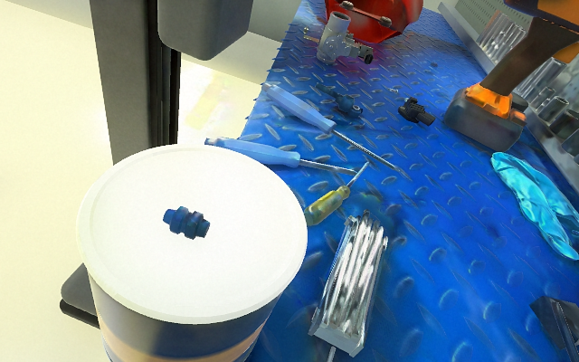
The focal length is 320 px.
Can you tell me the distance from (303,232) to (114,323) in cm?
9.2

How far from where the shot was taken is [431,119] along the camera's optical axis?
47.7 centimetres

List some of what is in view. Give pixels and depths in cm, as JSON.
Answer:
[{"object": "orange cordless drill", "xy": [557, 31], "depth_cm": 39.8}, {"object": "socket", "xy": [536, 103], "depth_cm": 59.1}, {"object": "blue rubber glove", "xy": [535, 202], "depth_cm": 40.3}]

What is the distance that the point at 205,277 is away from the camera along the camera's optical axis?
12.9cm

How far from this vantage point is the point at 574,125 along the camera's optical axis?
49.7cm

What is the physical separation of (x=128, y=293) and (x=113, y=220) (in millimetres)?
36

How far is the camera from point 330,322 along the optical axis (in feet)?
0.684

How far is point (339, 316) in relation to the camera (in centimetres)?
21.2

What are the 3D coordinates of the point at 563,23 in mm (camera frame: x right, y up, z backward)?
(338, 194, -393)

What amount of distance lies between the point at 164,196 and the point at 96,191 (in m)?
0.028

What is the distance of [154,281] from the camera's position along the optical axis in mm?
122

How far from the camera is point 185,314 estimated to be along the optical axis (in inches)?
4.53

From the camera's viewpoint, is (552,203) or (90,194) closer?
(90,194)

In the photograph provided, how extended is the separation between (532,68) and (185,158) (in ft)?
1.592

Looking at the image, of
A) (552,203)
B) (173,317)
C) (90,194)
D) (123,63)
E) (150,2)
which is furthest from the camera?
(123,63)

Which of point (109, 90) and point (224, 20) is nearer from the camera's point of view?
point (224, 20)

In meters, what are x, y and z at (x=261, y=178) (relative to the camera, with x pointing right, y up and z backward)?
(-0.016, 0.001, -0.182)

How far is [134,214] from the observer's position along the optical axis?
0.140 meters
